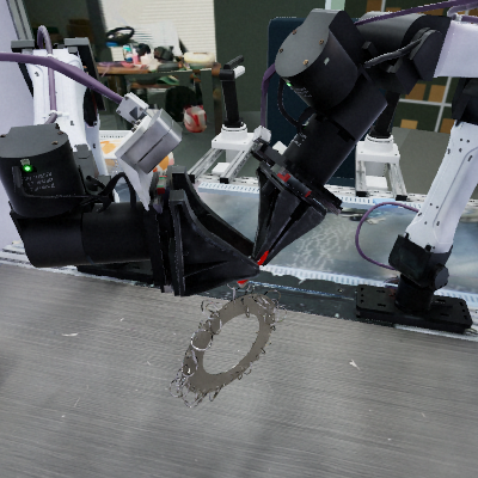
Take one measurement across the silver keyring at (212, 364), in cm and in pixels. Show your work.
Physical size ≈ 15.2 cm
Edge pixels: (188, 407), (253, 292)
Size in the image = √((253 − 188)² + (407 − 292)²) = 132 px
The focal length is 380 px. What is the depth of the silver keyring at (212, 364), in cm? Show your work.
Depth = focal length × physical size / size in the image = 380 × 15.2 / 132 = 43.8 cm
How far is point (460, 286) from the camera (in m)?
0.781
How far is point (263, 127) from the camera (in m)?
0.485
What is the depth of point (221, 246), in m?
0.344
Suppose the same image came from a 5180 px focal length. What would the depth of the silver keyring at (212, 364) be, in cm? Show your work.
Depth = focal length × physical size / size in the image = 5180 × 15.2 / 132 = 596.5 cm
